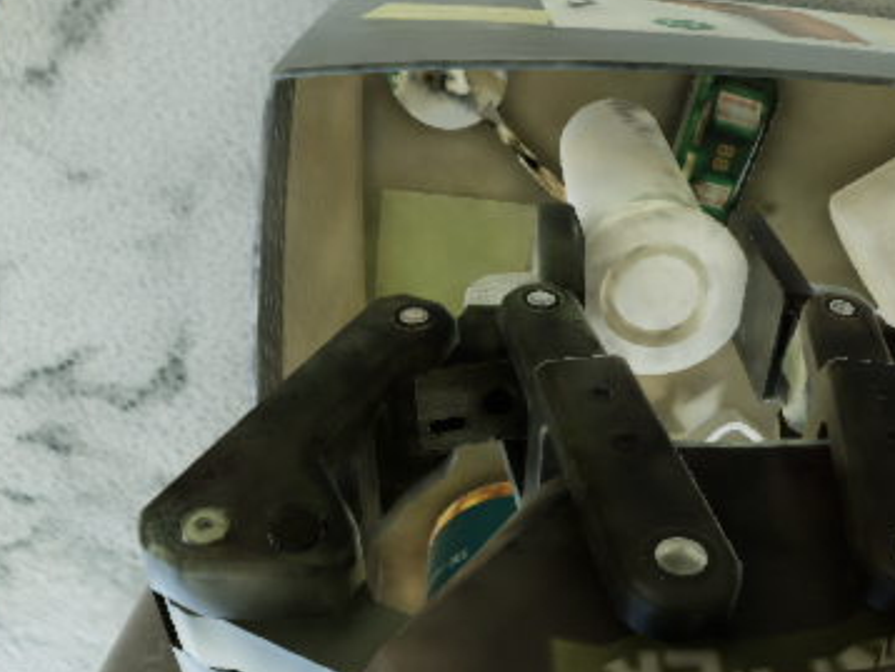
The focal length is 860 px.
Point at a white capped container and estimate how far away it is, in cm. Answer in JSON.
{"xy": [636, 163], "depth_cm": 17.9}
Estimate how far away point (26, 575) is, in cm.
37.5
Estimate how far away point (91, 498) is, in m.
0.350
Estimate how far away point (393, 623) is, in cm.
8.2
